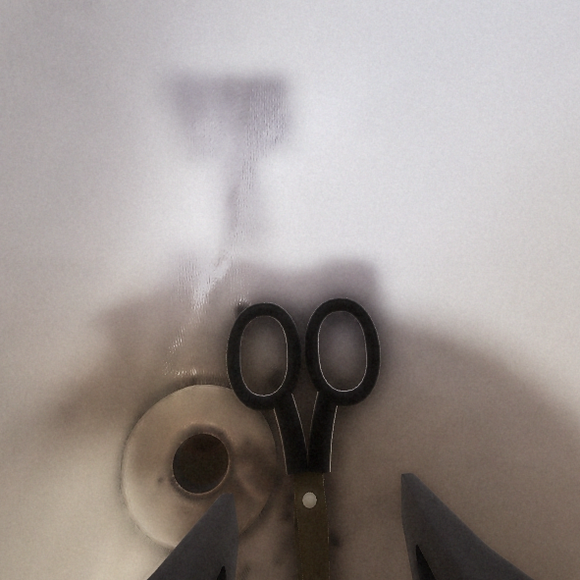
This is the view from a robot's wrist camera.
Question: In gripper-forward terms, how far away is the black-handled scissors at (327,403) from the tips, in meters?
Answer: Roughly 0.055 meters.

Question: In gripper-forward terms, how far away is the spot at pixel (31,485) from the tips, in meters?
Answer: Roughly 0.024 meters.

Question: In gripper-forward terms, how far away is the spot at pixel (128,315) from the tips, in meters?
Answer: Roughly 0.064 meters.

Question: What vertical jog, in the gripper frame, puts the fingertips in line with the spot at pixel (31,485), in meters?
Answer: Down by 0.017 meters.

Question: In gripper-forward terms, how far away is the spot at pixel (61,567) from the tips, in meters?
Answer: Roughly 0.023 meters.

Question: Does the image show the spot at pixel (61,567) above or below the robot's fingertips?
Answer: Below.

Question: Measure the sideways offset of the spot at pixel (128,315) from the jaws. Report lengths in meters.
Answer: Left by 0.071 meters.

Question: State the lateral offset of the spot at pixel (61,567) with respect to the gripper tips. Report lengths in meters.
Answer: Left by 0.085 meters.

